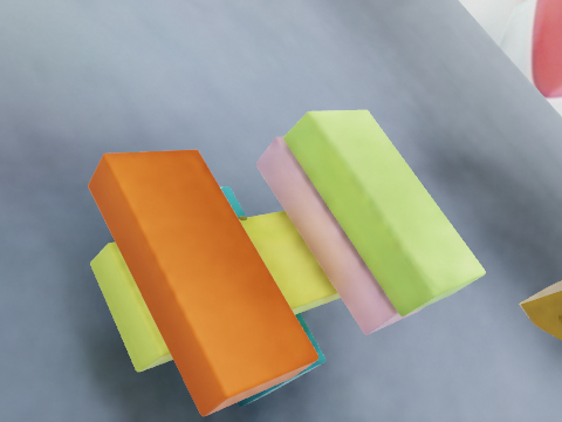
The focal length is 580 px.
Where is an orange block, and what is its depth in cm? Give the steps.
Position in the image: (214, 278)
Opposite edges: (142, 151), (262, 391)
Apparent span = √((262 − 142)² + (391 − 151)²) = 268 px
True span ≈ 6.2 cm
Distance from the camera = focal length × true span / apparent span = 580 × 6.2 / 268 = 13.4 cm
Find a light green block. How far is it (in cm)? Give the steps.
Position in the image: (383, 203)
Opposite edges: (321, 111), (445, 297)
Apparent span = √((445 − 321)² + (297 − 111)²) = 224 px
True span ≈ 6.3 cm
Distance from the camera = focal length × true span / apparent span = 580 × 6.3 / 224 = 16.3 cm
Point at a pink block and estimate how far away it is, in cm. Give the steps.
Position in the image: (275, 160)
Opposite edges: (260, 158), (395, 322)
Apparent span = √((395 − 260)² + (322 − 158)²) = 212 px
True span ≈ 6.3 cm
Distance from the camera = focal length × true span / apparent span = 580 × 6.3 / 212 = 17.2 cm
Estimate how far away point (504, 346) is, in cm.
27.9
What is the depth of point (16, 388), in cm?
14.9
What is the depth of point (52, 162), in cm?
19.8
